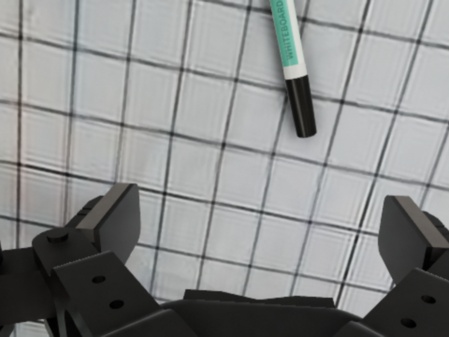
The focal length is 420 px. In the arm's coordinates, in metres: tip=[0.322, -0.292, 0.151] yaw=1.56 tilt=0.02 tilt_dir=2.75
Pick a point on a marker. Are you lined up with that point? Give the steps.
Marker: at (290, 33)
Where the gripper would land: (258, 120)
Offset right in the image: about 0.018 m
Offset up in the image: about 0.059 m
Image right, in the arm's axes = (cos(yaw), sin(yaw)) = (cos(1.56), sin(1.56)) = (0.011, 1.000)
Image up, in the arm's axes = (-sin(yaw), cos(yaw)) = (-1.000, 0.011)
Move = offset right * image right + offset up * image up = 0.018 * (0.011, 1.000) + 0.059 * (-1.000, 0.011) = (-0.059, 0.019) m
New position = tip + move = (0.322, -0.292) + (-0.059, 0.019) = (0.263, -0.273) m
Distance to move = sqrt((-0.059)^2 + 0.019^2) = 0.062 m
Lined up (within 0.02 m)? 0.062 >= 0.02, so no
